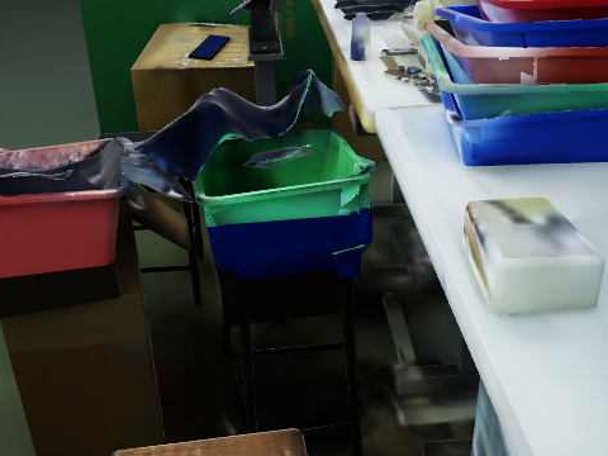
[request] How far does the red basket at <588, 63> lie from the point of view of this shot?
[reply] 105 cm
[request] please estimate depth for the brown cardboard box at <66, 365>
[reply] 152 cm
[request] does the red bin at <86, 237> sit further than 100 cm away from the lens
[reply] yes
[request] What's the camera depth reading for the stool at <276, 303>?
[reply] 147 cm
[request] What is the distance between the camera and the point at <207, 204>?
[reply] 131 cm
[request] Estimate depth: the point at <367, 60>.
[reply] 168 cm
[request] Any idea how far the point at <367, 60> is from the red basket at <588, 63>?
[reply] 69 cm
